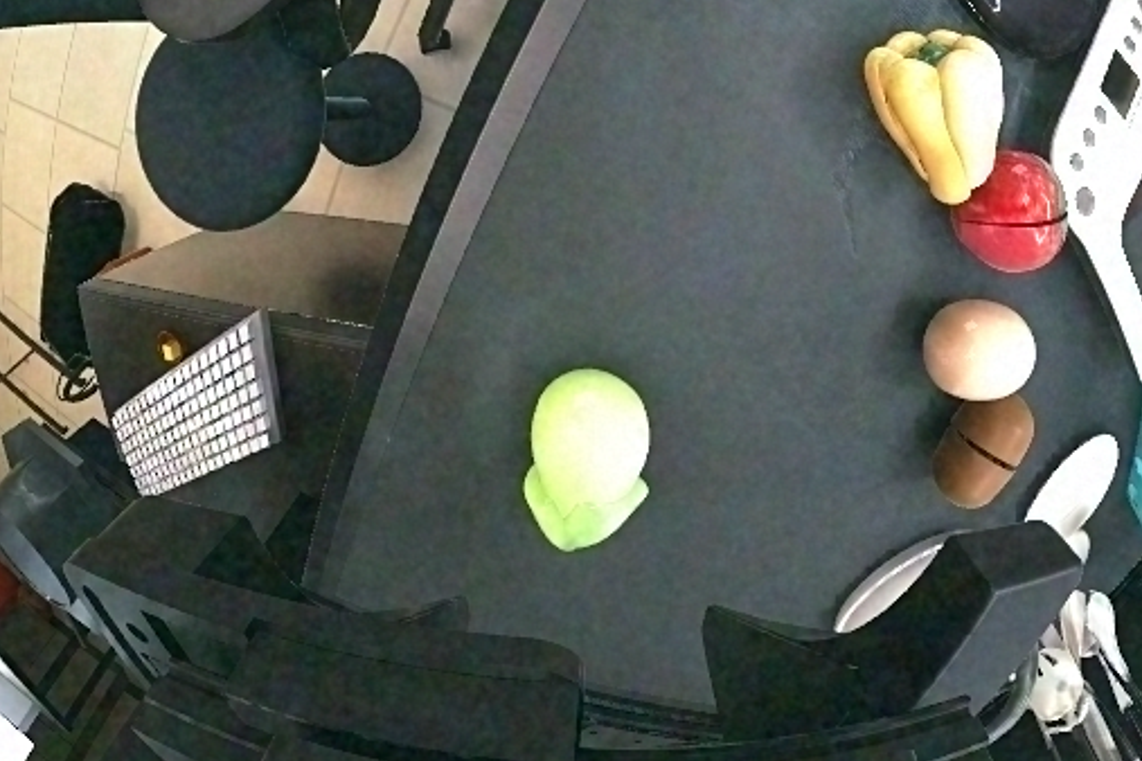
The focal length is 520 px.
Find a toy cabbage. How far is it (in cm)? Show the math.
Position in the image: (591, 408)
Opposite edges: (534, 460), (646, 460)
Apparent span = 646 - 534 = 112 px
Physical span: about 4.1 cm
Depth = focal length * physical span / apparent span = 520 * 4.1 / 112 = 19.0 cm
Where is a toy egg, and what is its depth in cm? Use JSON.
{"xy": [994, 365], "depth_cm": 14.8}
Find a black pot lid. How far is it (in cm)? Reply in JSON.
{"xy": [1025, 3], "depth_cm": 11.0}
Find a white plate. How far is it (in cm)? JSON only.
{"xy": [1062, 496], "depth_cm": 21.8}
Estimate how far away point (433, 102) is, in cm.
86.4
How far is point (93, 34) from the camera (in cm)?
79.6
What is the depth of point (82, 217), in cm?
84.3
